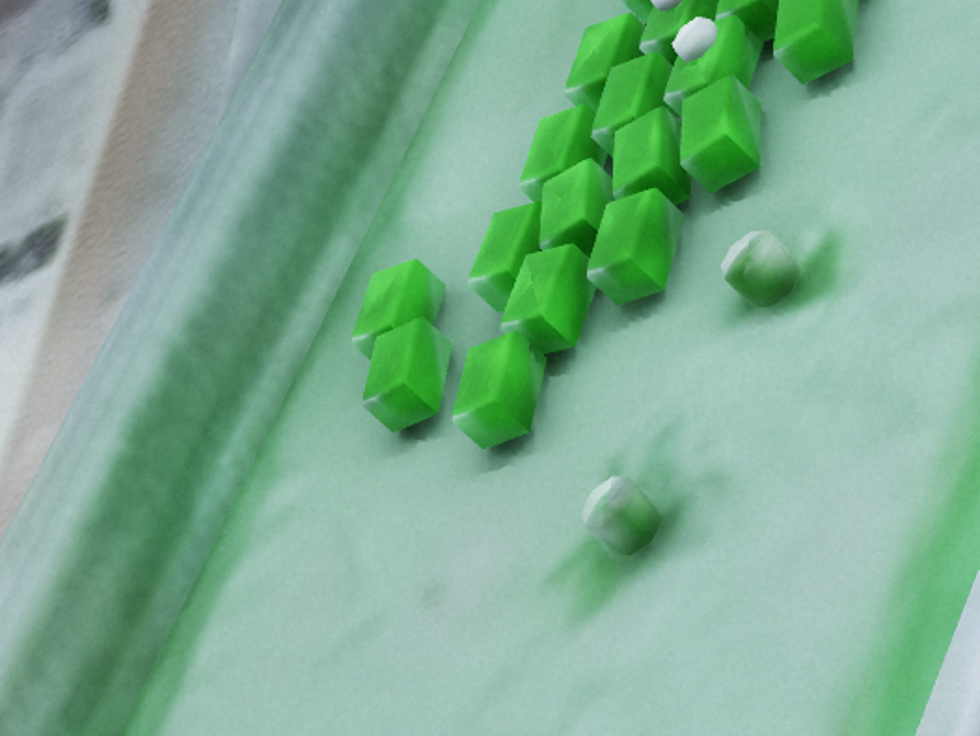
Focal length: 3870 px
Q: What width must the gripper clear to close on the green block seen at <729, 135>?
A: 0.4 inches
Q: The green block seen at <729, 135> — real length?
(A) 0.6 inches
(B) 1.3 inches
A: A
